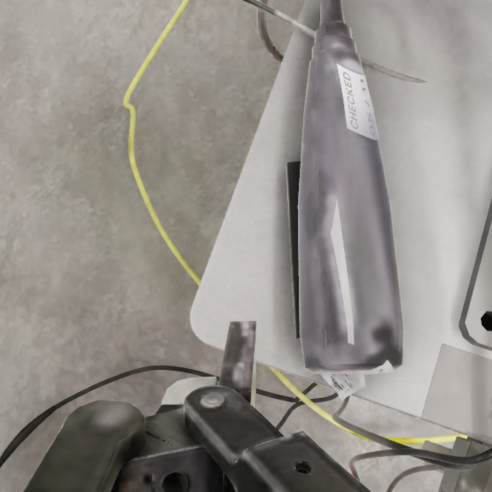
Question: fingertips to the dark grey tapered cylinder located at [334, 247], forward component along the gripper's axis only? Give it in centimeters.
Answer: ~11.2 centimeters

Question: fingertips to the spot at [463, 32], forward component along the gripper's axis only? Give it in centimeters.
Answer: ~22.0 centimeters

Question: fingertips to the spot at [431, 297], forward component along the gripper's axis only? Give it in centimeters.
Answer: ~14.4 centimeters

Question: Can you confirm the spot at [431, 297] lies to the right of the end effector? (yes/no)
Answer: yes

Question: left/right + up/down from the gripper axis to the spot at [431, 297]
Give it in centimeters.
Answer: 5.3 centimeters right / 4.4 centimeters down

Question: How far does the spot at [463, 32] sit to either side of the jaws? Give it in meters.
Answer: 0.079 meters right

